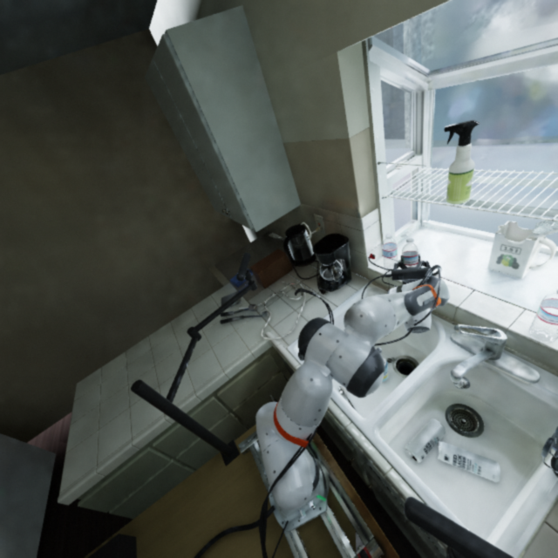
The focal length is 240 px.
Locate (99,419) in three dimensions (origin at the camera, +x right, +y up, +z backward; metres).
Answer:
(-0.875, -0.688, -1.195)

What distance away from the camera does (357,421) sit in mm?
829

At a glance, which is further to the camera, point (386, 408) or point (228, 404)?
point (228, 404)

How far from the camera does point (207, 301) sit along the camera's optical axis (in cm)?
165.2

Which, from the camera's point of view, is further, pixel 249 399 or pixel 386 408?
pixel 249 399

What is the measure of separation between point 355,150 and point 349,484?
3.998ft

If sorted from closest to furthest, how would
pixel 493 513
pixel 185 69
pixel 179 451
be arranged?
pixel 493 513, pixel 185 69, pixel 179 451

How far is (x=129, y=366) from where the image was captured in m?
1.41

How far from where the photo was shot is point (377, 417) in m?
0.82

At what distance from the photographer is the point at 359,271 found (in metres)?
1.34

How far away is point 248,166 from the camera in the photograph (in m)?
1.20

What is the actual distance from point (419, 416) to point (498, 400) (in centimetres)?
26.6

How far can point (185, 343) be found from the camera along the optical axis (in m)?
1.41

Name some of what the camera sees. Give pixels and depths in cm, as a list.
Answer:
- clear plastic bottle (410,259): 100.4 cm
- faucet (519,369): 77.7 cm
- white jug (513,258): 90.1 cm
- wire shelf (497,207): 80.0 cm
- cupboard door (163,54): 95.9 cm

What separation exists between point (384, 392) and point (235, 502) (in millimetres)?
741

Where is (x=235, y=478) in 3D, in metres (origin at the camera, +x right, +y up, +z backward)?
(-0.174, -0.803, -0.986)

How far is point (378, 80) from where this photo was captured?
0.85 metres

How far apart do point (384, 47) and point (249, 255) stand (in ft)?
2.78
